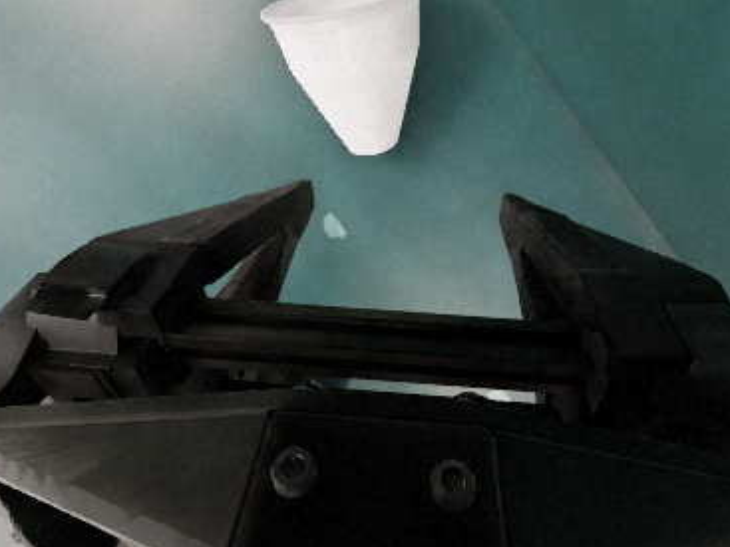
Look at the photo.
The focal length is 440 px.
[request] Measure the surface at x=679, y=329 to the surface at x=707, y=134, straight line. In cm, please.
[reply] 23.5 centimeters
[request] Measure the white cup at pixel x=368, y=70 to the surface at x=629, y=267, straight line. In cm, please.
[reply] 15.1 centimeters
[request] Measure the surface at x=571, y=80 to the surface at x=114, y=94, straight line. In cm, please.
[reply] 28.4 centimeters
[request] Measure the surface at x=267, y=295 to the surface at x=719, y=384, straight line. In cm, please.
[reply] 10.8 centimeters
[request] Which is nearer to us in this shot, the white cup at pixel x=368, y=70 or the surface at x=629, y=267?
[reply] the surface at x=629, y=267
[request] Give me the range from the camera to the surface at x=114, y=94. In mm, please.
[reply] 283 millimeters
